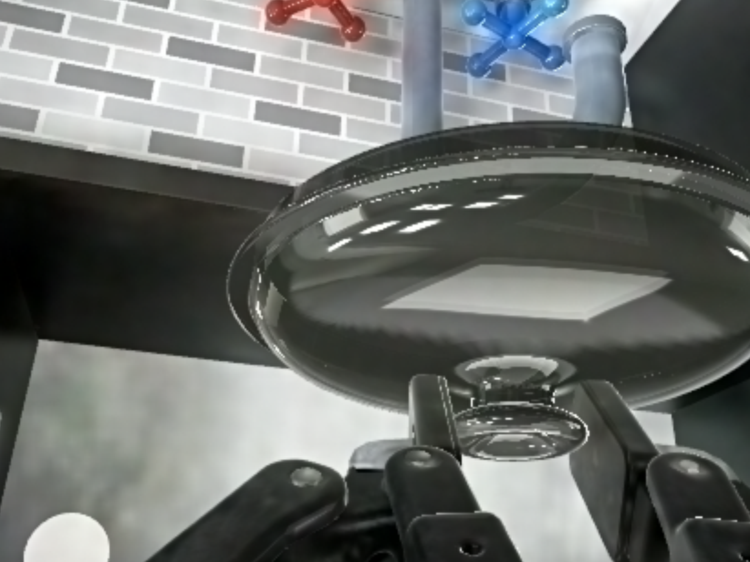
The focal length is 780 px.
With 0.09 metres more along my pointing direction, would I still be short of the blue faucet handle at pixel (513,24)? True or false? true
With 0.2 metres more along my pointing direction, would I still be short of the tap spout at pixel (418,121)? True or false? false
Relative to the TCP, is the blue faucet handle at pixel (513,24) off to the right? True or false? true
Give the two-axis move, ignoring depth, that centers the gripper on the tap spout at pixel (418,121). Give it in m. Just the number. Positive means right and down. [-0.013, -0.053]
wrist view, fingers at the blue faucet handle at pixel (513,24), up or down? up
